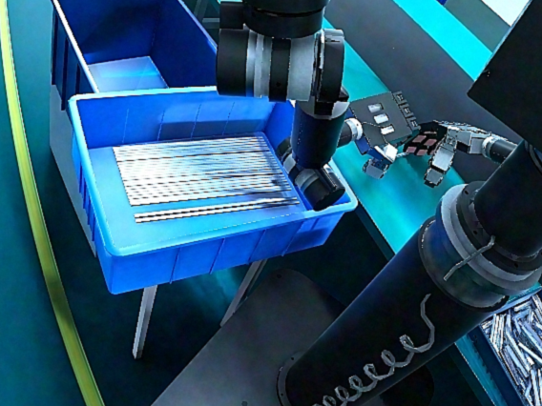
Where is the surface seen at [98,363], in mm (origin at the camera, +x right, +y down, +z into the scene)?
(-508, 467, 1330)

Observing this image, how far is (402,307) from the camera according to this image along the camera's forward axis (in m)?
0.67

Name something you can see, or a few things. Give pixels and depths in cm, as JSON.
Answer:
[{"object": "blue crate", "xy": [171, 240], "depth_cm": 82.7}]

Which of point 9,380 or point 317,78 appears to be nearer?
point 317,78

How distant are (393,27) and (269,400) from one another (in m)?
1.39

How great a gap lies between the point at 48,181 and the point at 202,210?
2.882 feet

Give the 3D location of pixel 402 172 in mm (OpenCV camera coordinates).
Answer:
(320, -76, 1169)

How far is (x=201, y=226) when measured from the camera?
3.486ft

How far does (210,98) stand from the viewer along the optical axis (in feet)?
3.73

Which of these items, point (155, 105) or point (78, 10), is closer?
point (155, 105)

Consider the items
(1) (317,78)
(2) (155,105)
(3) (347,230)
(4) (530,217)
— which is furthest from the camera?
(3) (347,230)

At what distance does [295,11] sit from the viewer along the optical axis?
51.3 centimetres

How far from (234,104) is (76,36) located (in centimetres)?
68.7

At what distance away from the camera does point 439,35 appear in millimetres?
1840

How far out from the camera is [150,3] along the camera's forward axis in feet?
5.02

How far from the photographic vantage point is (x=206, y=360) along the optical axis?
1.04 metres

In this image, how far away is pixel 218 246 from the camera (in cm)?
92.4

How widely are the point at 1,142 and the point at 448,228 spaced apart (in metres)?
1.70
